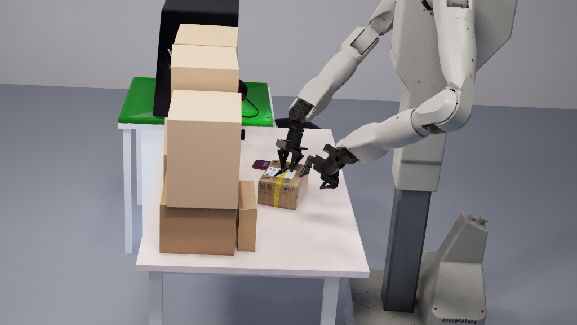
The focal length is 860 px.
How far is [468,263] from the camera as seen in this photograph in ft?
11.049

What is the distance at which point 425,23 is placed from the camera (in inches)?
114.73

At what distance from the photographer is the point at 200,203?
9.082 ft

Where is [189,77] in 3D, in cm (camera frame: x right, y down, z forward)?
(-33.5, -29.0, 290.4)

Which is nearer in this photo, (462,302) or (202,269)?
(202,269)

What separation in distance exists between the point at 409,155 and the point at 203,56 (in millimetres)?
827

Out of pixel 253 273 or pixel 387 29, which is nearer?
pixel 253 273

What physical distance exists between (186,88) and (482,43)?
102.9cm

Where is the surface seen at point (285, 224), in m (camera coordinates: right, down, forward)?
(-0.009, 0.223, 3.098)

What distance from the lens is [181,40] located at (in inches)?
124.08

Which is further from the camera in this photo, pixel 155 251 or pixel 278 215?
pixel 278 215

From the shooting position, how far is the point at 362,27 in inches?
133.31

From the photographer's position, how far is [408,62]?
9.753 ft

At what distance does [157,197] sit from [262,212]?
1.330 feet

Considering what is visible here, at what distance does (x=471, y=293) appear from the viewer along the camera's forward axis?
10.835ft

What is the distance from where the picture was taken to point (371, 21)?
11.059 ft

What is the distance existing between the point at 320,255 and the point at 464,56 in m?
0.839
